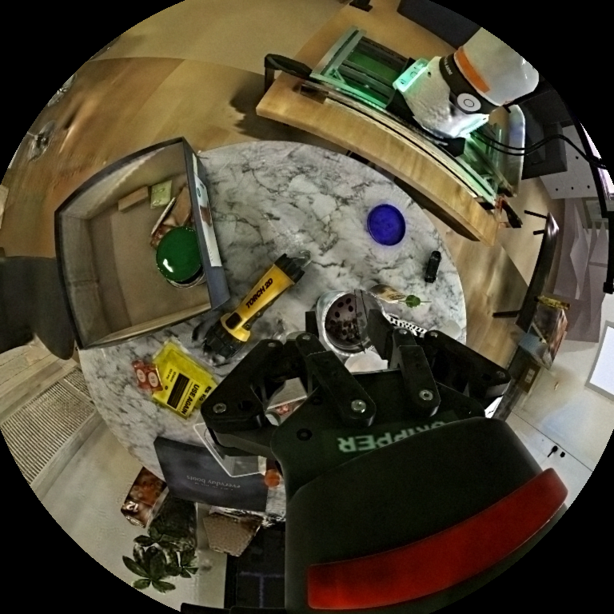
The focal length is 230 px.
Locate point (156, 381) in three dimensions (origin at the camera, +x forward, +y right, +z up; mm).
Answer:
(402, -329, -163)

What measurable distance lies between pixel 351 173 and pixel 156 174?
37.7cm

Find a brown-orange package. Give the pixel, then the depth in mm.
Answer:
(144,498), 416 mm

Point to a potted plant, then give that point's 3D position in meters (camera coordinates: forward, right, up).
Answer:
(182, 529), at (0.407, -0.410, -0.735)

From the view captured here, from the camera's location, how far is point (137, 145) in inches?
32.57

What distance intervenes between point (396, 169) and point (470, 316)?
1496 mm

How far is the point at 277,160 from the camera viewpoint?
367mm

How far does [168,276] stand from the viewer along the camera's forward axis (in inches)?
12.23

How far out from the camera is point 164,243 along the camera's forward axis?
303mm

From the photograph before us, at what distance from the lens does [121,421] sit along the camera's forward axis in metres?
0.415

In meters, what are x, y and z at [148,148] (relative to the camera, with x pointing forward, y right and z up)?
(0.225, -0.241, 0.241)

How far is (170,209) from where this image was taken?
0.350 metres

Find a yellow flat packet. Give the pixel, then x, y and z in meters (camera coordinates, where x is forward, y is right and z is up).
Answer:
(179, 393), at (0.421, -0.280, -0.191)

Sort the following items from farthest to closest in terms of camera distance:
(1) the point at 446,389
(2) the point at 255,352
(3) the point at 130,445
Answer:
1. (3) the point at 130,445
2. (2) the point at 255,352
3. (1) the point at 446,389

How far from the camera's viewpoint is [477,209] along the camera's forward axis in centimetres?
38.5

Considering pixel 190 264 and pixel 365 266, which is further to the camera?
pixel 365 266

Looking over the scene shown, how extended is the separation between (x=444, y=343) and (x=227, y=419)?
111mm

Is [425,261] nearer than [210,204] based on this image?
No

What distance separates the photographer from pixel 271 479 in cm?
28.5

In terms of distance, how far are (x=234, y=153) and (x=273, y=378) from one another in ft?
1.387

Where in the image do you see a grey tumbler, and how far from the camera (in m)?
(356, 340), 0.357 m
